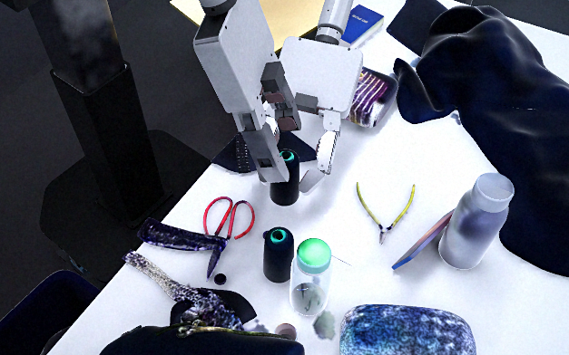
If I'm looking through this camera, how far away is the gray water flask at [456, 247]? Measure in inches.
36.8 inches or so.
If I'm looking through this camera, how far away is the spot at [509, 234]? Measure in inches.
39.5 inches or so.
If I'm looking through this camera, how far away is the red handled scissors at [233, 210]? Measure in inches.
40.9 inches or so.
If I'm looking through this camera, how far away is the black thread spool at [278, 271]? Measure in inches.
36.0 inches or so.
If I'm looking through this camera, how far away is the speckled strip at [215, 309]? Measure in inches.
35.7 inches or so.
